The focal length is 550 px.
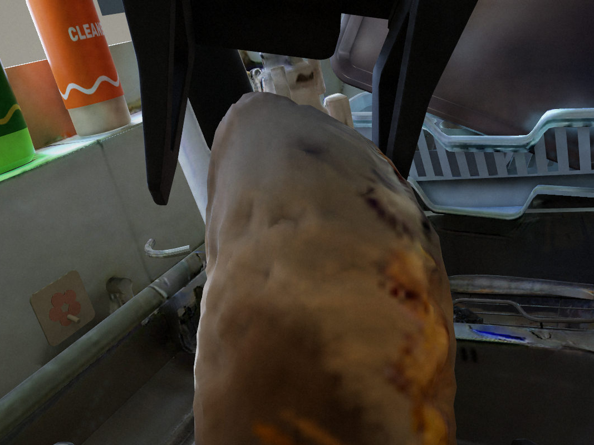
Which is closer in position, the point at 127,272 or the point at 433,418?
the point at 433,418

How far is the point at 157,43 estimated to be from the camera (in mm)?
143

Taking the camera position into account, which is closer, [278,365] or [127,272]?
[278,365]

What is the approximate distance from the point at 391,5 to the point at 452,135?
57.4 cm

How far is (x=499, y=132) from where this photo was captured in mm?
711

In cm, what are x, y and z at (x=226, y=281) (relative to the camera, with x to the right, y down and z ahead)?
(-1.4, 1.2, 11.0)

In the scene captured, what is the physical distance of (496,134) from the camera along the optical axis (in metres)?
0.711

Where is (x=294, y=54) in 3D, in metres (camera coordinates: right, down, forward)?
(-0.001, -0.064, 0.208)

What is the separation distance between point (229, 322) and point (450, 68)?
27.44 inches

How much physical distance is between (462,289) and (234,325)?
0.716 metres

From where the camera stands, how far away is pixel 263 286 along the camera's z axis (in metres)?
0.106

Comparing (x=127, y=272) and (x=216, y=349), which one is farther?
(x=127, y=272)

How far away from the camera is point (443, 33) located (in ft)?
0.486

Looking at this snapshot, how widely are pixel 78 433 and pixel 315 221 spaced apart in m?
0.485

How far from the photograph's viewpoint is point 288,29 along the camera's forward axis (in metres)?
0.195

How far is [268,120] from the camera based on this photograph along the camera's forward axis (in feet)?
0.412

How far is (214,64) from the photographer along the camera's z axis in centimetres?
33.4

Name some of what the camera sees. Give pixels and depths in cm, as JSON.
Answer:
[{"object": "pale blue tray", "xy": [542, 193], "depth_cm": 71.3}]
